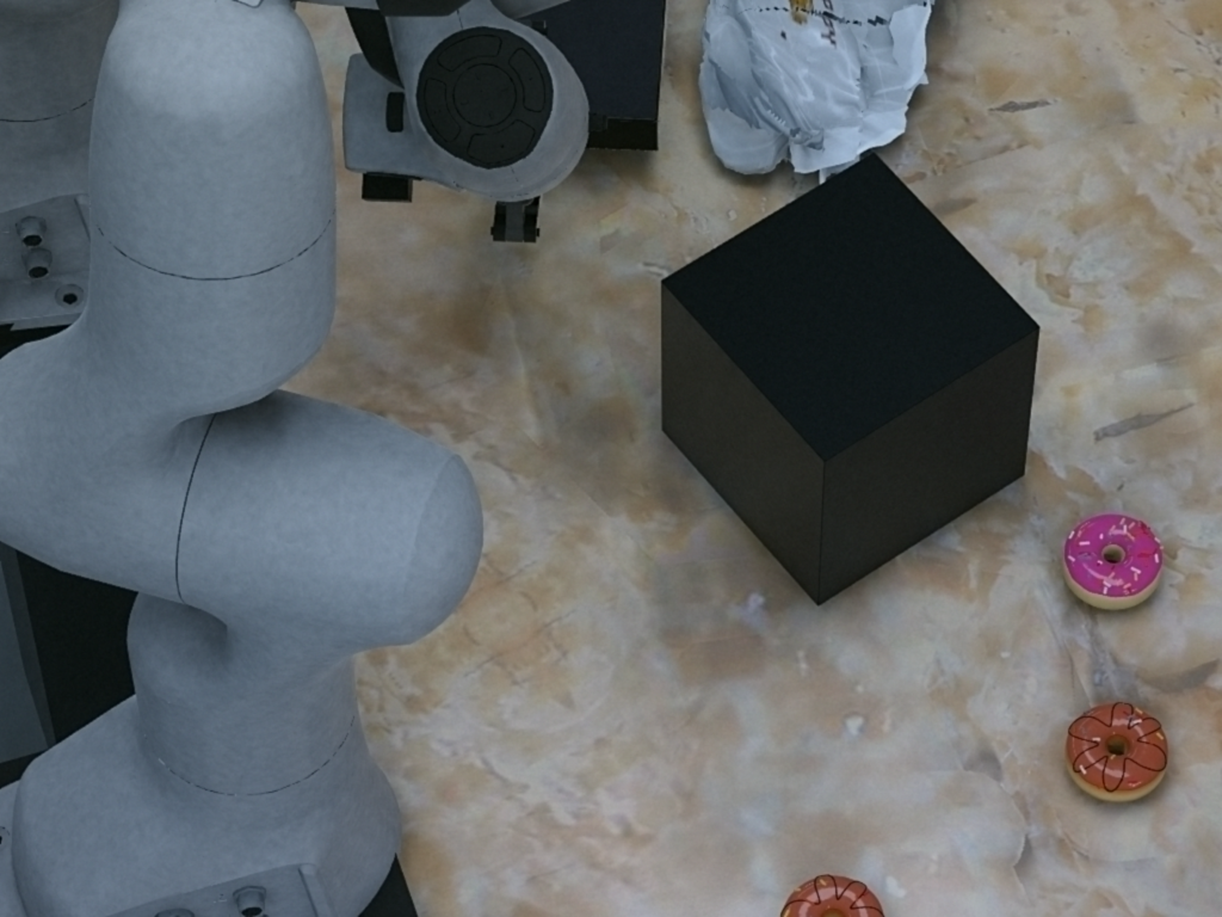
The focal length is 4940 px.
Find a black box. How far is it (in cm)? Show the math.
Position in the image: (782, 334)
Endpoints: (753, 224), (945, 525)
Size in pixels = sqrt((945 - 753)^2 + (525 - 224)^2) = 357 px
Real size ≈ 20.3 cm
Depth = focal length * real size / size in pixels = 4940 * 20.3 / 357 = 280.9 cm
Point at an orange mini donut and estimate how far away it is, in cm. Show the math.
Position in the image: (1117, 727)
Endpoints: (1064, 752), (1168, 752)
Size in pixels = 1168 - 1064 = 104 px
Real size ≈ 5.5 cm
Depth = focal length * real size / size in pixels = 4940 * 5.5 / 104 = 261.2 cm
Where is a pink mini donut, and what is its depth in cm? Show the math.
Position in the image: (1130, 585)
Endpoints: (1062, 561), (1163, 561)
Size in pixels = 1163 - 1062 = 101 px
Real size ≈ 5.5 cm
Depth = focal length * real size / size in pixels = 4940 * 5.5 / 101 = 269.0 cm
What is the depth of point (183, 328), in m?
2.185
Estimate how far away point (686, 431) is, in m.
2.735
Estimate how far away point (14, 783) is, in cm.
262.7
